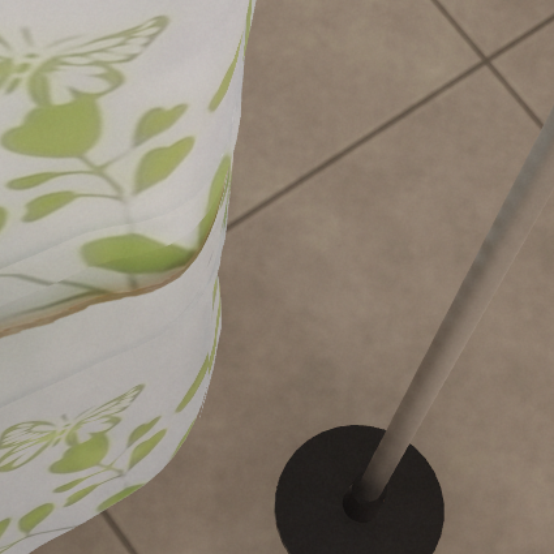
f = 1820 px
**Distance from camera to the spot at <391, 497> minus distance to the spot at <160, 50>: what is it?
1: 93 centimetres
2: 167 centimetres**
1: 93 centimetres

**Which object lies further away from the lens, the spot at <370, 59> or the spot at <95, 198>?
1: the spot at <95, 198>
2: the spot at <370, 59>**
2: the spot at <370, 59>

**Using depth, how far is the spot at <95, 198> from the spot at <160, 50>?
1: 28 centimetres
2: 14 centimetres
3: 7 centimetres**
2: 14 centimetres

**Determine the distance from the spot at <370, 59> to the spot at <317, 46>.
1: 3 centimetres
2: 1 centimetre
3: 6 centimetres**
3: 6 centimetres

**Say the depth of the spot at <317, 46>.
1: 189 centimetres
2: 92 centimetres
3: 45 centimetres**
1: 189 centimetres

